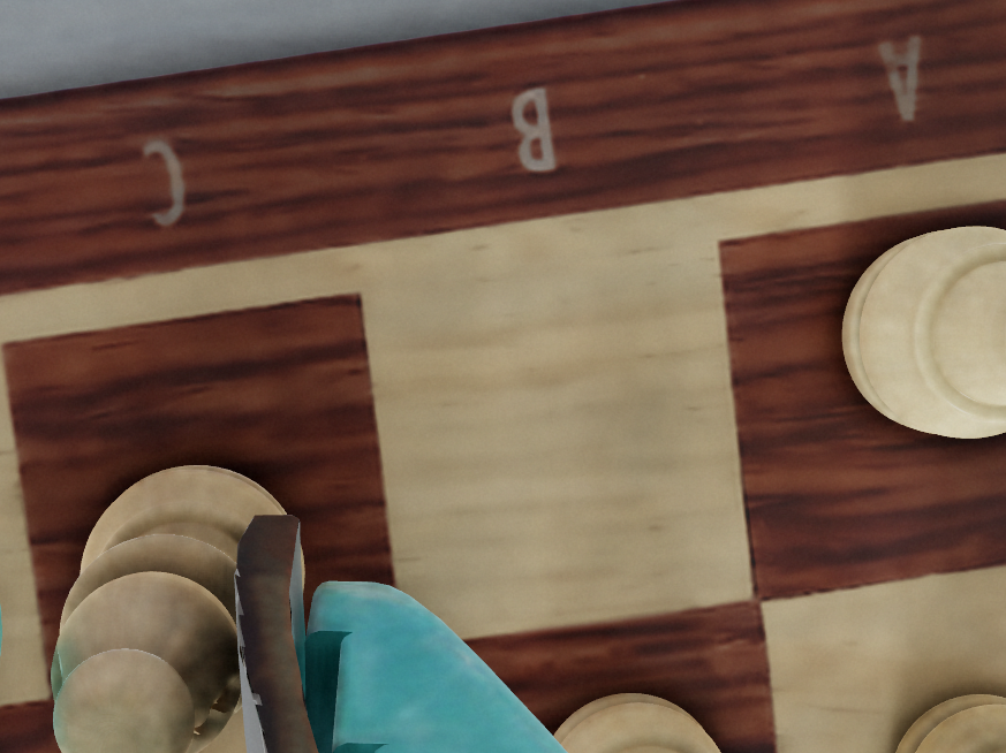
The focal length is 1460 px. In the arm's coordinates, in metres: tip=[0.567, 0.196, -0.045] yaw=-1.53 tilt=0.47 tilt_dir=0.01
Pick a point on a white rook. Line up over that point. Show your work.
White rook: at (943, 322)
Going straight down, the gripper lands at: (317, 512)
Offset right in the picture ≈ 0.048 m
Offset up in the picture ≈ 0.016 m
Picture right, in the arm's axes = (cos(yaw), sin(yaw)) = (cos(-1.53), sin(-1.53)) = (0.041, -0.999)
Picture up, in the arm's axes = (-sin(yaw), cos(yaw)) = (0.999, 0.041)
Move = offset right · picture right + offset up · picture up = 0.048 · (0.041, -0.999) + 0.016 · (0.999, 0.041) = (0.018, -0.047) m
Goal = tip + move = (0.567, 0.196) + (0.018, -0.047) = (0.585, 0.149) m
Length of the move = √(0.018² + (-0.047)²) = 0.050 m
Lined up already (within 0.02 m)? 0.050 ≥ 0.02, so no
